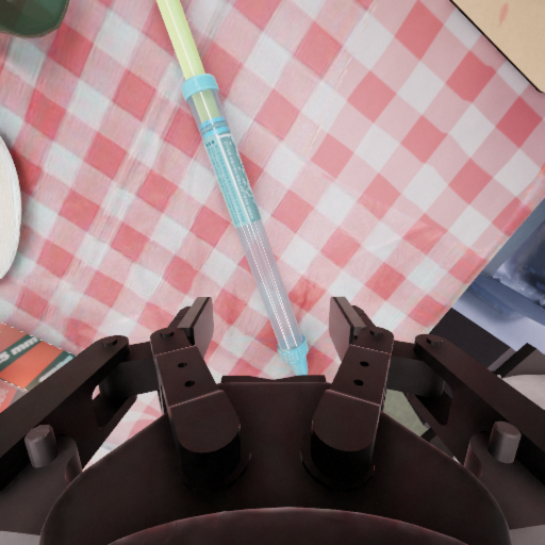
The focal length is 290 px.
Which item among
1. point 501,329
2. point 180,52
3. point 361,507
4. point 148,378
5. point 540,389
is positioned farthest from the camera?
point 501,329

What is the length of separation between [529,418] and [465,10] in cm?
32.2

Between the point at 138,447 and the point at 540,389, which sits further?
the point at 540,389

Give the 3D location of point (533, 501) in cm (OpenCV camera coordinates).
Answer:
(5.2, 4.6, 5.8)

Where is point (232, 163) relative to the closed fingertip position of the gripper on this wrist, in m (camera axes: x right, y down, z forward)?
(-0.034, -0.117, 0.100)

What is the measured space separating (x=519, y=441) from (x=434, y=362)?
0.097ft

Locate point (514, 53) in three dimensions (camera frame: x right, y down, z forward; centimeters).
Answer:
(20.9, -18.8, 25.0)

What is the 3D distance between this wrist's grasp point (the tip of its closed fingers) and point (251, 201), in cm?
14.3

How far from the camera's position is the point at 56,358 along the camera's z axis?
1.051ft

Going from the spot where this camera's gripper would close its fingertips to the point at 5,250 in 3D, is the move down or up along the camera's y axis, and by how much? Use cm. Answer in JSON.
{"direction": "up", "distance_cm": 4.4}

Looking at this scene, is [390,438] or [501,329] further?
[501,329]

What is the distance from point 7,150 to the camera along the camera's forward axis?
0.867 feet

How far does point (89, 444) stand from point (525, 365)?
1.377 ft

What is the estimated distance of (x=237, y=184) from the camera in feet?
0.843

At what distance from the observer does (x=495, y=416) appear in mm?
72

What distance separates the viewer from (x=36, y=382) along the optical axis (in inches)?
11.24

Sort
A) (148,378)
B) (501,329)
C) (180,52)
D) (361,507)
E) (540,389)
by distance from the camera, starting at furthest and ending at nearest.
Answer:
(501,329) > (540,389) > (180,52) > (148,378) > (361,507)

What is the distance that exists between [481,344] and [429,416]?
1.138 feet

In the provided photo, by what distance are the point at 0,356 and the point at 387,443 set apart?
1.236ft

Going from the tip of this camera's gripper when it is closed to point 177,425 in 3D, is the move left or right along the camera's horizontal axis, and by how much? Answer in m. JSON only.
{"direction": "left", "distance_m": 0.018}

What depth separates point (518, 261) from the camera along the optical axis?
451 millimetres

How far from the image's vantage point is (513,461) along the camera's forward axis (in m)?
0.067

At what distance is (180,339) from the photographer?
0.344ft

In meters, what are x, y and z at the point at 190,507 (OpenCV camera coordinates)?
(-0.014, 0.041, 0.051)

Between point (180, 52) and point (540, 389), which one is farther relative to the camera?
point (540, 389)

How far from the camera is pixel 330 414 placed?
6.0 cm
